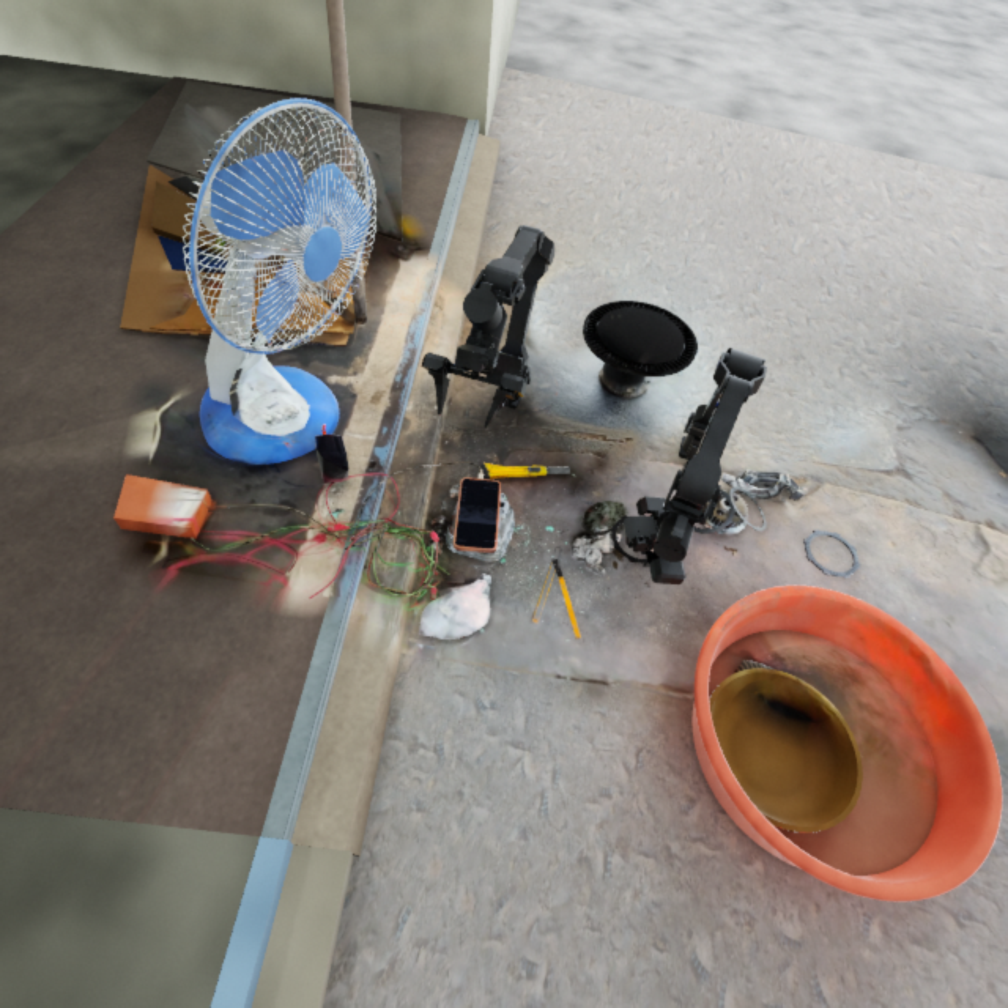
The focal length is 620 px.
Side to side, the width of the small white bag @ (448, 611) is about 0.3 feet.
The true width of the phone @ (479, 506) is 0.3 feet.
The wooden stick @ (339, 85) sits 4.1 feet from the camera.
